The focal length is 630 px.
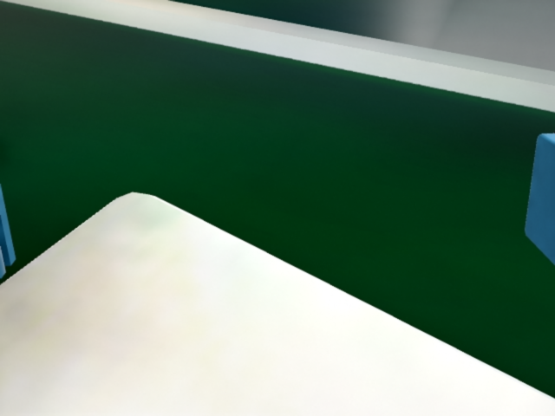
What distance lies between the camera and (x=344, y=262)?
26.3 centimetres

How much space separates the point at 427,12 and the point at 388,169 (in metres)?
0.172

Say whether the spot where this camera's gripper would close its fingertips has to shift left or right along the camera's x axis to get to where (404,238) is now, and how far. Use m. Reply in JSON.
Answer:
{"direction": "right", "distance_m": 0.056}

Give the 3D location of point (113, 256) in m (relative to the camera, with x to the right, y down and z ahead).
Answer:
(-0.056, 0.017, 0.216)

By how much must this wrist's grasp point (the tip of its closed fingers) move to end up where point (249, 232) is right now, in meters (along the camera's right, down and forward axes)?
(-0.011, 0.013, 0.186)

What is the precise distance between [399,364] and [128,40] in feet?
1.001

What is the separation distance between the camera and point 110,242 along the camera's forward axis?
0.222 m

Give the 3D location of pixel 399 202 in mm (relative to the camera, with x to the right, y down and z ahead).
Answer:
(56, -3, 291)

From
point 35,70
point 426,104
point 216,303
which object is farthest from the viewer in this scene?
point 35,70

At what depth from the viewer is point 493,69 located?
36.8cm

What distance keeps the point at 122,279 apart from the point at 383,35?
265 mm

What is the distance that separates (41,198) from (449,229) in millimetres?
188

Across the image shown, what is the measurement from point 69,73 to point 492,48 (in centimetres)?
25.9

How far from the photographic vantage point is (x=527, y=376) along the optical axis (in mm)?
222

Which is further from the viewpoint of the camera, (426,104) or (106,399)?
(426,104)

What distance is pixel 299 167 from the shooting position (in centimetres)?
31.1

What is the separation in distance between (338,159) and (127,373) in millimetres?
168

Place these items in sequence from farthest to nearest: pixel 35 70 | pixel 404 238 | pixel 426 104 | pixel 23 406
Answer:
pixel 35 70, pixel 426 104, pixel 404 238, pixel 23 406

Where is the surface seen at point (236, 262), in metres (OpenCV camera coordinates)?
(-0.014, 0.018, 0.214)

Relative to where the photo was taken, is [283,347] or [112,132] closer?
[283,347]

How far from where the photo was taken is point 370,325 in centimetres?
19.5

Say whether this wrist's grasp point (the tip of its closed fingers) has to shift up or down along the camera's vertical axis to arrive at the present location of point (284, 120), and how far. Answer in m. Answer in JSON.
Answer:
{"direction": "up", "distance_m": 0.045}

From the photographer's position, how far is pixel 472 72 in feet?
1.205

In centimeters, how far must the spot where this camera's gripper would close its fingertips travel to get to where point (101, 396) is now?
11.3

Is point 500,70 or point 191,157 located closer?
point 191,157

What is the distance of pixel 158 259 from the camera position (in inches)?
8.48

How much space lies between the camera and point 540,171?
88 millimetres
